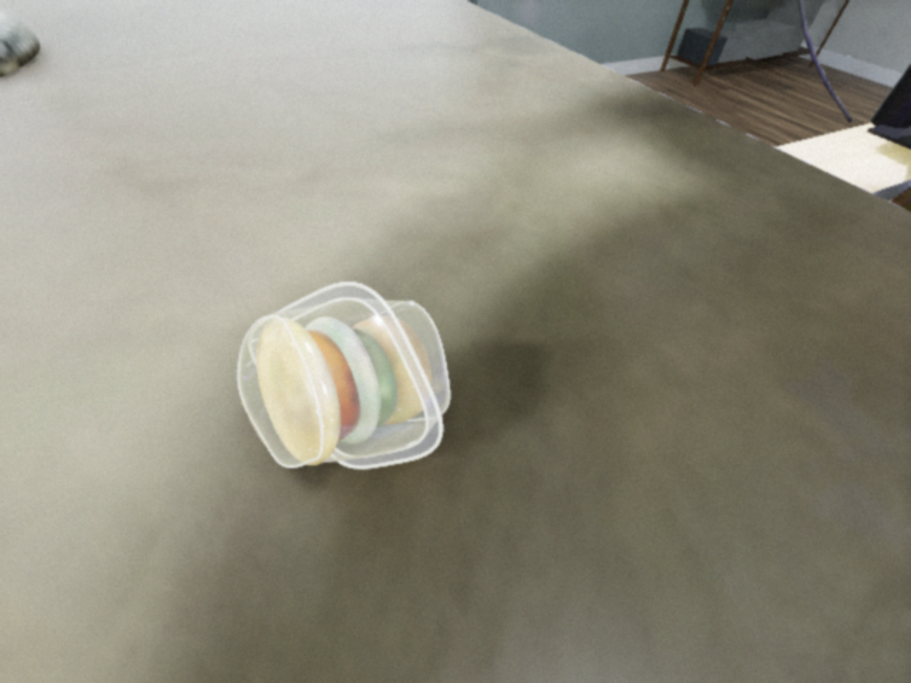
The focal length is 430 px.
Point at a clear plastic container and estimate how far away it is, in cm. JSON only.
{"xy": [386, 380], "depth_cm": 7.3}
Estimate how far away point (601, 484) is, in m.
0.094
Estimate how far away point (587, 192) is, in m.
0.176
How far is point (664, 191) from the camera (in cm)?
17.8
